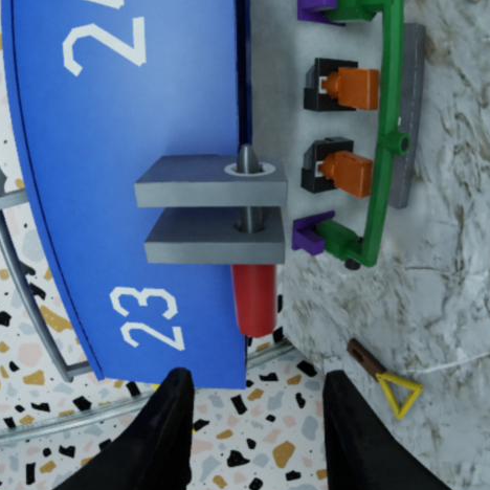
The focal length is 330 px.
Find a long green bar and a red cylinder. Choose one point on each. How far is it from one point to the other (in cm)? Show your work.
Long green bar: at (360, 4), depth ≈ 18.6 cm
Red cylinder: at (257, 301), depth ≈ 11.9 cm
Difference across the image ≈ 20.0 cm
Depth difference = 18.6 - 11.9 = 6.7 cm
Distance = √(difference across the image² + depth difference²) = √(20.0² + 6.7²) = 21.1 cm
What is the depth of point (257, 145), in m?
0.248
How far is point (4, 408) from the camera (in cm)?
51.3
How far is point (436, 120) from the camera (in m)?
0.312
